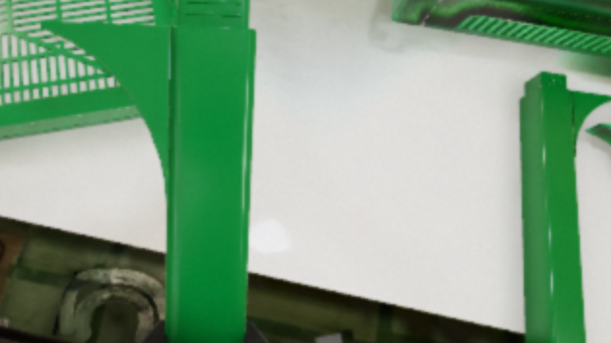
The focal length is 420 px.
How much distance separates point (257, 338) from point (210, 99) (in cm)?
5.5

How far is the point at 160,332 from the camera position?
9.3cm

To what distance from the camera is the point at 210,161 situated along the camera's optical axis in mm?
90

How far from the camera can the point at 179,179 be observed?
0.291ft

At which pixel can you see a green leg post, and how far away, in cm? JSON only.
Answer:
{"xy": [187, 88], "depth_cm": 8.7}

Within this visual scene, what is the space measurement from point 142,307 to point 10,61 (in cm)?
69.9

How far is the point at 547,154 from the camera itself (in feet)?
0.896

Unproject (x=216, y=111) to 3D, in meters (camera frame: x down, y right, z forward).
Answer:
(-0.013, -0.021, 0.089)

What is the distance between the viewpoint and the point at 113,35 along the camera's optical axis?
83mm

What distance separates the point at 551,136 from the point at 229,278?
0.242 meters

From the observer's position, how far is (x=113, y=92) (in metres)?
0.193

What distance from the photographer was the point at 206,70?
0.088m

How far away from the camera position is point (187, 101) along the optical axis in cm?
8.8

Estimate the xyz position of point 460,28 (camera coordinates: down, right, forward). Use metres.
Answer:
(-0.093, 0.093, 0.303)
